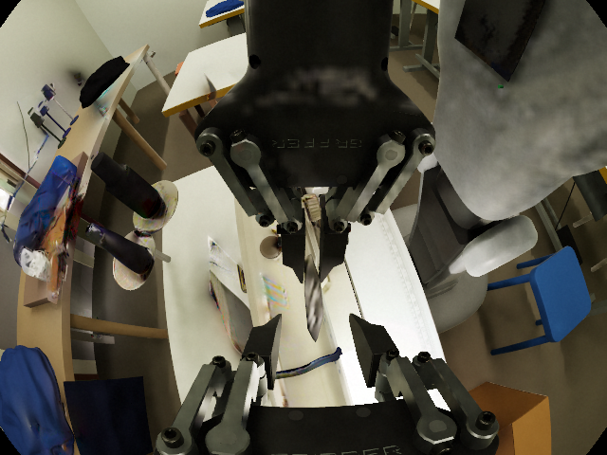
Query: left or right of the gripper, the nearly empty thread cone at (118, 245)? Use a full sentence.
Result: In this image, the nearly empty thread cone at (118, 245) sits on the gripper's left.
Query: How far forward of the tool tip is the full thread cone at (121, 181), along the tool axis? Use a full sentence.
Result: The gripper's remaining advance to be level with the full thread cone at (121, 181) is 16.2 cm.
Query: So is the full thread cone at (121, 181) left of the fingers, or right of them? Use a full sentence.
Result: From the hand's current position, the full thread cone at (121, 181) is to the left.
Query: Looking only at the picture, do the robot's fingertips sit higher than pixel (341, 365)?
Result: Yes.
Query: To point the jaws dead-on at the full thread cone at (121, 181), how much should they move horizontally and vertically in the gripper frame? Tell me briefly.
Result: You'd move 28.3 cm left and 11.3 cm up.
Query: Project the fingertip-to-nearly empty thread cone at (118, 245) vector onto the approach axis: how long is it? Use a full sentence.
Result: The forward distance from the fingertips along the gripper's axis to the nearly empty thread cone at (118, 245) is 13.6 cm.
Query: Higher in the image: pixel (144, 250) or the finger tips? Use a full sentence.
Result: Pixel (144, 250) is higher in the image.
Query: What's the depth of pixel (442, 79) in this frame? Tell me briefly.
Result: The distance between the lens and pixel (442, 79) is 21.8 cm.
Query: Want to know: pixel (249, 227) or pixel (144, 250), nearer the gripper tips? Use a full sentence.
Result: Checking pixel (249, 227) against pixel (144, 250), the one nearer my gripper is pixel (249, 227).
